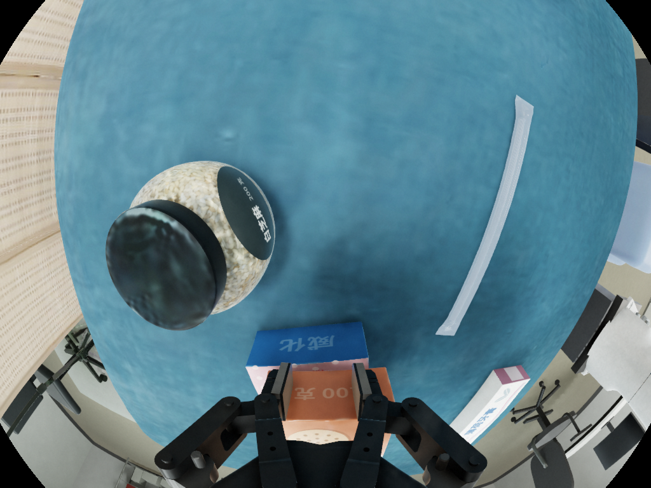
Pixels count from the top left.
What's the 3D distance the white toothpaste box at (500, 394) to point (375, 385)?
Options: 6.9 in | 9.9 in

9.9 in

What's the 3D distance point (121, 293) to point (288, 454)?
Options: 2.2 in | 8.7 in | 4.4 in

4.4 in

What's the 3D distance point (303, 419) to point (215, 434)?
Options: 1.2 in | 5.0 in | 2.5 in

2.5 in

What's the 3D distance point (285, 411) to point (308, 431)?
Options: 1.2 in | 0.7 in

1.2 in

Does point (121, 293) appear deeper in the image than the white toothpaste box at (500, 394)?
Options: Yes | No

No

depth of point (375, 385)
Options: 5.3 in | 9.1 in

5.3 in

